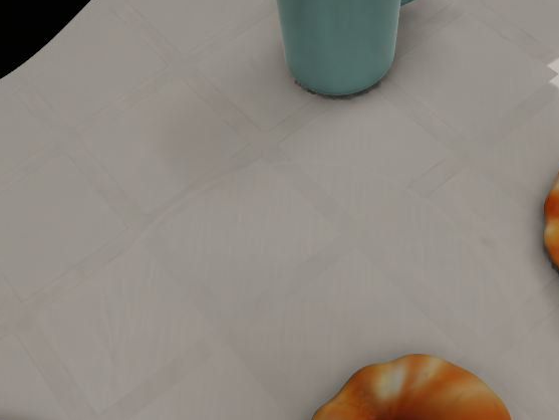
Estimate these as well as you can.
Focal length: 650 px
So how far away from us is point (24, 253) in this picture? Approx. 15.2 inches.
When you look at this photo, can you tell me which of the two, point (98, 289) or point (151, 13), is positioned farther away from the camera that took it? Point (151, 13).
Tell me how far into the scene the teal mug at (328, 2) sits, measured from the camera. Approx. 14.1 inches.
